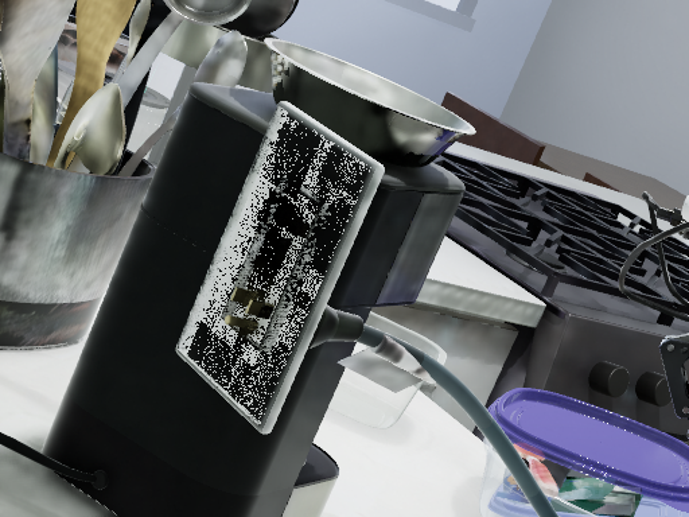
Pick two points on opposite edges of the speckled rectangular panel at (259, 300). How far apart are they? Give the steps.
True span: about 12.0 cm
Opposite edges: (219, 394), (333, 132)
Apparent span = sqrt((333 - 219)^2 + (394 - 132)^2) = 286 px
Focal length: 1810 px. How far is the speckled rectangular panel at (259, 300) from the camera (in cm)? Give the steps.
Distance = focal length * true span / apparent span = 1810 * 12.0 / 286 = 75.9 cm
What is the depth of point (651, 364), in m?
2.302
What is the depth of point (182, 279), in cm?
103.8
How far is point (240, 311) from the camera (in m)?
0.767
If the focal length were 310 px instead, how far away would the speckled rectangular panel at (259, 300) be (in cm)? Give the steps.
Distance = focal length * true span / apparent span = 310 * 12.0 / 286 = 13.0 cm
